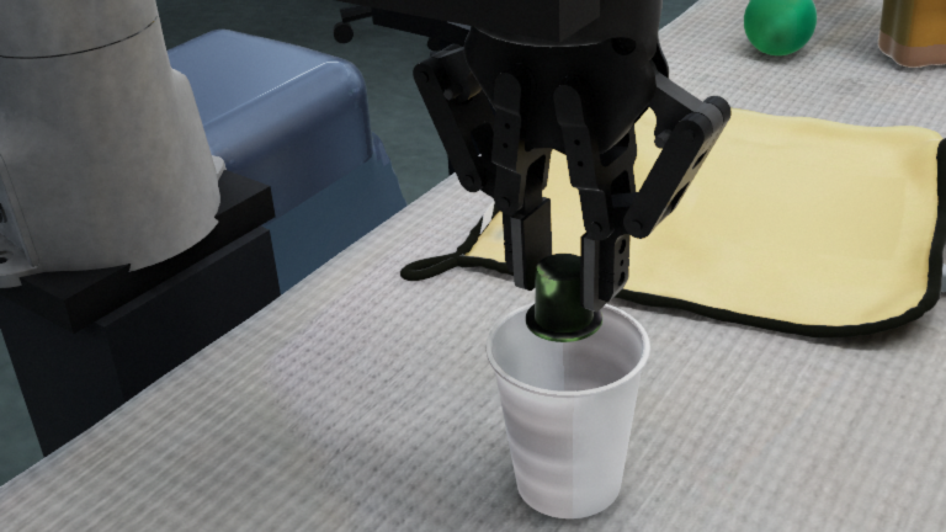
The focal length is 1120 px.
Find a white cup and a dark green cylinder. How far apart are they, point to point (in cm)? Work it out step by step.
White cup: at (541, 407), depth ~ 48.7 cm
Dark green cylinder: at (557, 283), depth ~ 47.6 cm
Gap across the image ~ 5.4 cm
Depth gap = 48.7 - 47.6 = 1.1 cm
Total distance = sqrt(gap across the image**2 + depth gap**2) = sqrt(5.4**2 + 1.1**2) = 5.5 cm
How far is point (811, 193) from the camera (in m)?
0.773
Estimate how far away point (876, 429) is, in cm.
57.4
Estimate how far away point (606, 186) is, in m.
0.441
